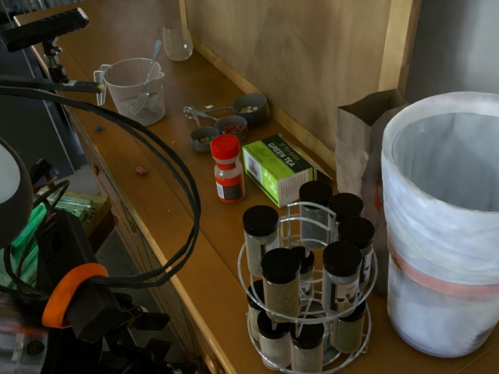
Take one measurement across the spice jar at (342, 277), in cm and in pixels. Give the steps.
Real size ≈ 4.3 cm
Endpoints: (322, 277), (359, 278)
Apparent size = sqrt((359 - 322)^2 + (278 - 277)^2) = 37 px
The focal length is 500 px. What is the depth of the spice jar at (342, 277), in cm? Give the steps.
Depth = focal length * real size / apparent size = 500 * 4.3 / 37 = 58.1 cm
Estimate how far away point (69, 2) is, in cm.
203.5
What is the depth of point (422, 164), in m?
0.690
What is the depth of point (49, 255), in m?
0.440
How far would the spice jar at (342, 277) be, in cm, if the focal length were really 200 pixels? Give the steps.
Depth = focal length * real size / apparent size = 200 * 4.3 / 37 = 23.2 cm
